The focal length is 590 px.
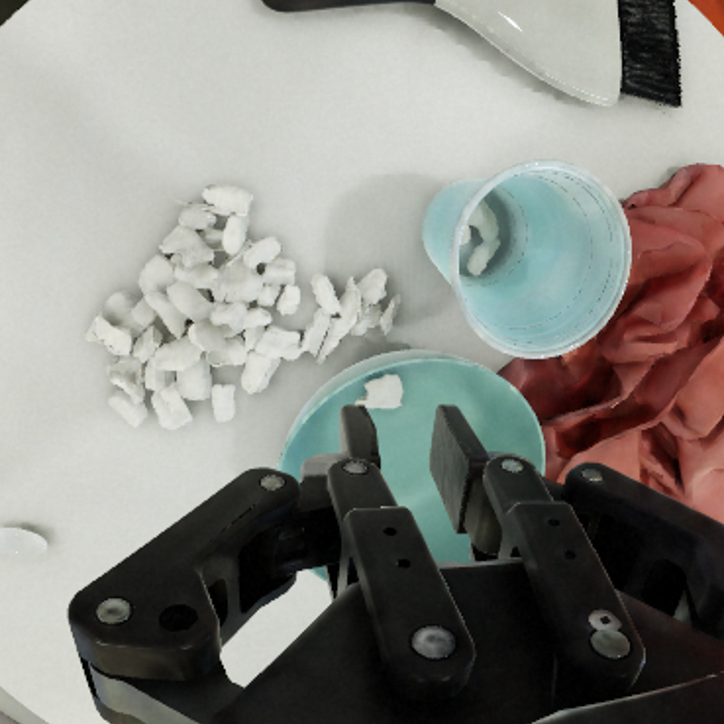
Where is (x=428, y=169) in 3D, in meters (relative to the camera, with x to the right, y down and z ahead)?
(0.044, -0.119, 0.352)

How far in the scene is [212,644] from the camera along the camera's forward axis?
0.08 m

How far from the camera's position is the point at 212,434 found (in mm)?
392

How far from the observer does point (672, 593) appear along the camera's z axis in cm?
11.5

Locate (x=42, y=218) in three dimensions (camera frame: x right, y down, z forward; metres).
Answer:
(-0.202, -0.091, 0.325)

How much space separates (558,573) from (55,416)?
1.233 ft

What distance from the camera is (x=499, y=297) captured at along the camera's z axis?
1.109ft

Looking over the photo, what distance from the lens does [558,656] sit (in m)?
0.08

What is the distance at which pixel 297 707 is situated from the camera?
0.220 feet

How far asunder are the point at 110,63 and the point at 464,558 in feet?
1.31

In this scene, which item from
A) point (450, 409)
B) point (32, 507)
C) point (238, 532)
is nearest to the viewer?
point (238, 532)

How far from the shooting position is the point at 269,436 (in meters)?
0.40

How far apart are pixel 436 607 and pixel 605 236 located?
0.24 metres

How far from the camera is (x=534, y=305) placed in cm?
31.6

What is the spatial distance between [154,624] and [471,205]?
0.21 meters

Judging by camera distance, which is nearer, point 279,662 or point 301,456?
point 279,662

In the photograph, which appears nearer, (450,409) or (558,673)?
(558,673)
